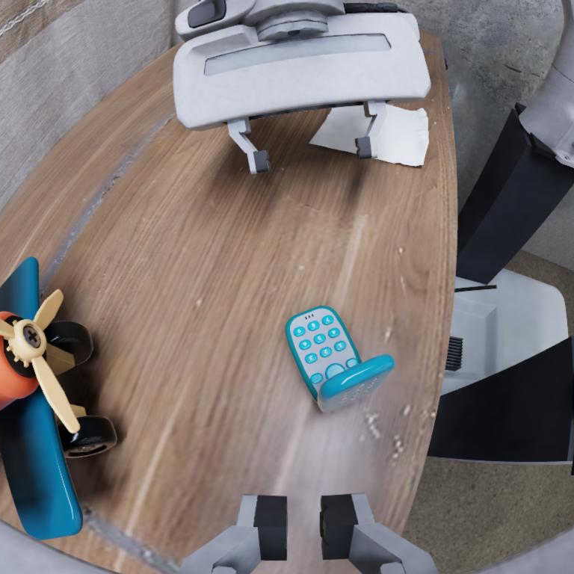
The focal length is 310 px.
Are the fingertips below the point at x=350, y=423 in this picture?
Yes.
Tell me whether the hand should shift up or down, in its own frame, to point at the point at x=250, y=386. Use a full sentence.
To aim directly at the point at x=250, y=386, the end effector must shift, in its own frame, down.
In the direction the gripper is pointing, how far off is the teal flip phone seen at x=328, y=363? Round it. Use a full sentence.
To be level with the teal flip phone seen at x=328, y=363, the gripper must still advance 16 cm.
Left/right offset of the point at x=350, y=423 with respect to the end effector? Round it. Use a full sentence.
Measured sideways from the fingers, the position of the point at x=350, y=423 is 4 cm right.
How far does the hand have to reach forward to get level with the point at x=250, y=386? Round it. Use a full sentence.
For the fingertips to be even with the point at x=250, y=386, the arm must advance 16 cm.
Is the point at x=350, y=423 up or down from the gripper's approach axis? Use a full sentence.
To aim directly at the point at x=350, y=423, the end effector must shift, in its own frame, down.
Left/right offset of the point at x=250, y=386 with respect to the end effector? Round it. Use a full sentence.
The left/right displacement of the point at x=250, y=386 relative to the tool tip is 4 cm left.
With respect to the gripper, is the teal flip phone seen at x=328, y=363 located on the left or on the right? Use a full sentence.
The teal flip phone seen at x=328, y=363 lies to the gripper's right.
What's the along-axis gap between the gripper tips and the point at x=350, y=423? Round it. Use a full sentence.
In the gripper's forward direction, the gap from the tips to the point at x=350, y=423 measures 14 cm.
